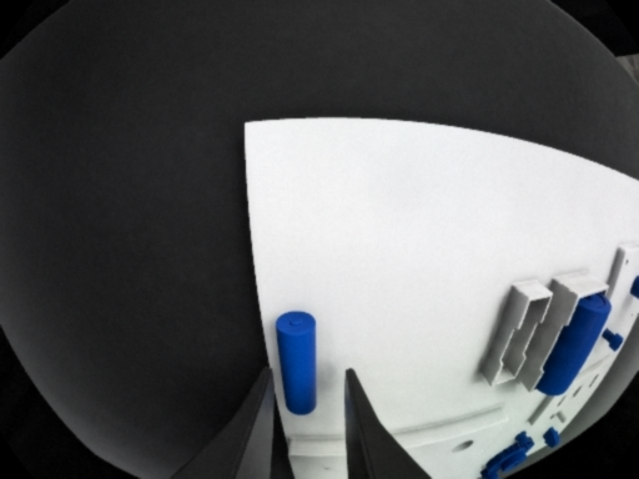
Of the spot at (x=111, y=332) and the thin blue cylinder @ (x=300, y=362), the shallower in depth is the thin blue cylinder @ (x=300, y=362).
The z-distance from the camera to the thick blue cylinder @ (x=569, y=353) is 8 cm.
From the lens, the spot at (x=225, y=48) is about 7 cm away.
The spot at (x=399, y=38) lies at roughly 7 cm from the camera.
